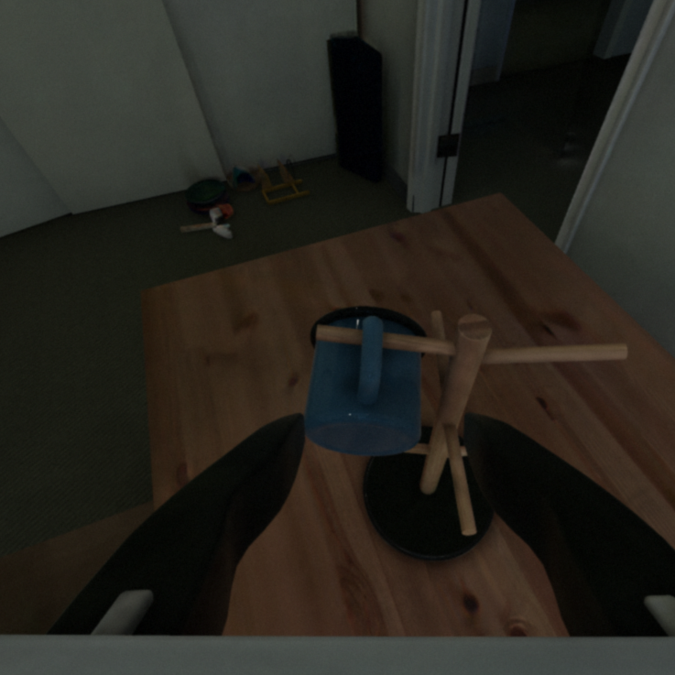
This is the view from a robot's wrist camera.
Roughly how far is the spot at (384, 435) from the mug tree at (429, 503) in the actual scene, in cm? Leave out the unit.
24.7
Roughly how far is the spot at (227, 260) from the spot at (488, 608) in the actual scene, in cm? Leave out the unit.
177.2
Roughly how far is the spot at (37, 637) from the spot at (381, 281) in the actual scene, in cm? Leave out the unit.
67.9
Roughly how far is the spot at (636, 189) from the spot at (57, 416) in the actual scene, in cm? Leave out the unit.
184.4
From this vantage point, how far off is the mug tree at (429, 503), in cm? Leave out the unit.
45.9
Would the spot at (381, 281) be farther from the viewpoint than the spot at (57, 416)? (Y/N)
N.
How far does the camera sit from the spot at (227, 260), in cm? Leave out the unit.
192.4
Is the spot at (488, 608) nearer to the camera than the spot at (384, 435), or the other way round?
spot at (384, 435)
